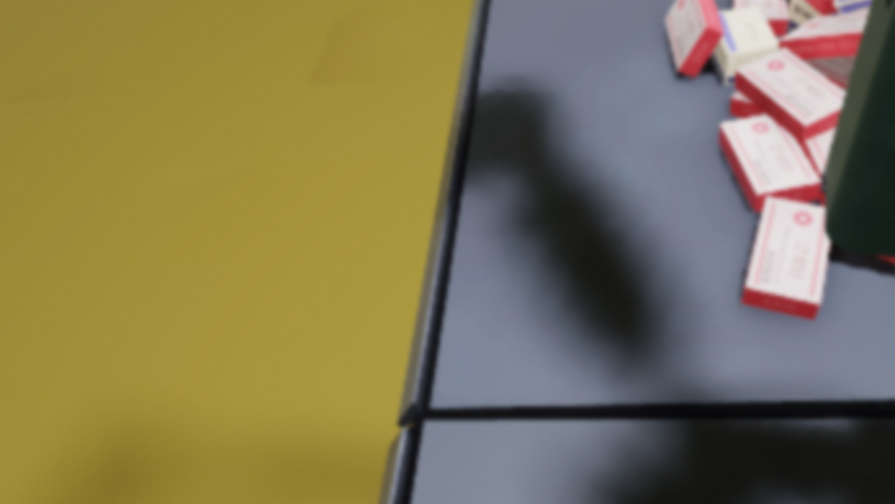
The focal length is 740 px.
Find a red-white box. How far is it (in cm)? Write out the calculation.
Position in the image: (775, 81)
Opposite edges: (770, 118), (811, 66)
Apparent size = sqrt((811 - 770)^2 + (118 - 66)^2) = 66 px
Physical size ≈ 4.4 cm
Distance = focal length * physical size / apparent size = 740 * 4.4 / 66 = 49.3 cm
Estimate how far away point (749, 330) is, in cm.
38.3
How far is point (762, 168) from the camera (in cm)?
43.7
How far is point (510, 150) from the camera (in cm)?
49.7
